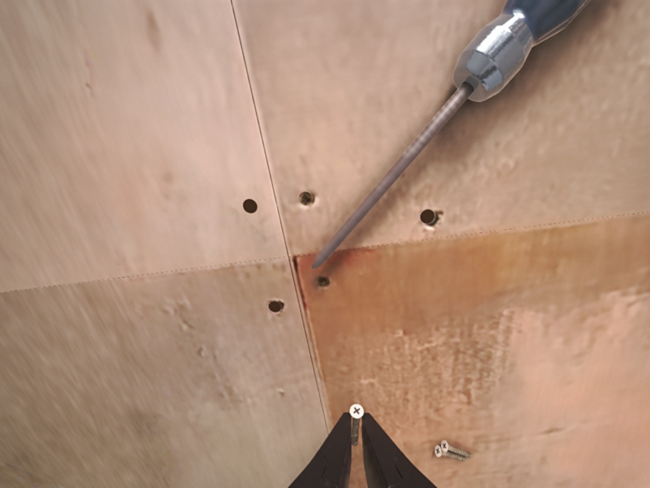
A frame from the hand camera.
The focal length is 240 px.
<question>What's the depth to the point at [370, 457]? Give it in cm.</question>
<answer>9.5 cm</answer>
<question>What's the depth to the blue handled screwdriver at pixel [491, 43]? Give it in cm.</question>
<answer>8.3 cm</answer>
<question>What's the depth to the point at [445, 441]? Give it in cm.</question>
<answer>17.5 cm</answer>
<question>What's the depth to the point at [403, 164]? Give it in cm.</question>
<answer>10.6 cm</answer>
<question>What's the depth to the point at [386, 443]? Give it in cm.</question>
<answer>9.5 cm</answer>
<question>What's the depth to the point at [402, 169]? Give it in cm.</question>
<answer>10.7 cm</answer>
